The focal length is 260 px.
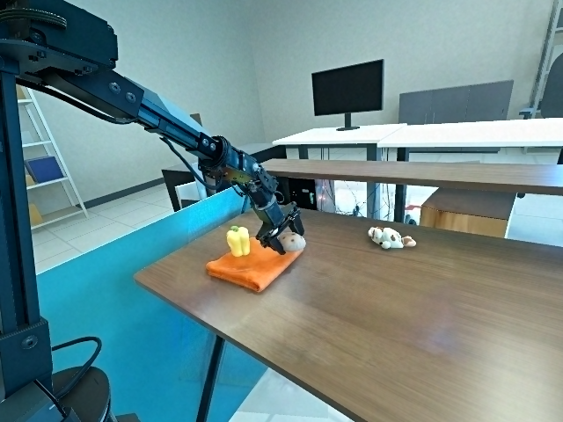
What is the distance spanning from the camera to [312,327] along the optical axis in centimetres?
37.6

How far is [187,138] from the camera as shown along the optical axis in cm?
29.7

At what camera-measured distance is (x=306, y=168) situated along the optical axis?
71.0 centimetres

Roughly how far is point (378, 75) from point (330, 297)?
1.99 metres

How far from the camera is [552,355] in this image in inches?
11.69

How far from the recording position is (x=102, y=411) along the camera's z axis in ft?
0.70

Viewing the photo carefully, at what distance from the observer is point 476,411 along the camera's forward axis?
10.13 inches

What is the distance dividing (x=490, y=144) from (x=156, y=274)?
1502mm

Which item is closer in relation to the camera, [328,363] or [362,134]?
[328,363]

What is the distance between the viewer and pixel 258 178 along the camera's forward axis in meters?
0.41

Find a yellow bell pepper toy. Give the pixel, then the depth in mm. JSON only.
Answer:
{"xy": [235, 238], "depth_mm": 522}

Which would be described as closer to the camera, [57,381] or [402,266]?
[57,381]

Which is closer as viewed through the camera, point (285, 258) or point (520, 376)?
point (520, 376)

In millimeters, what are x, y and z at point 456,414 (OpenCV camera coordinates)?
(172, 201, 257)

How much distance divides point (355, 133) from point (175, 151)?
6.348 feet

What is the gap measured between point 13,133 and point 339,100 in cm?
226.9

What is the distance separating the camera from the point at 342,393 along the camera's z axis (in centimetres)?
28.8

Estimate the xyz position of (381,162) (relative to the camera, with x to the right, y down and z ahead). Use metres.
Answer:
(0.257, -0.126, 0.670)
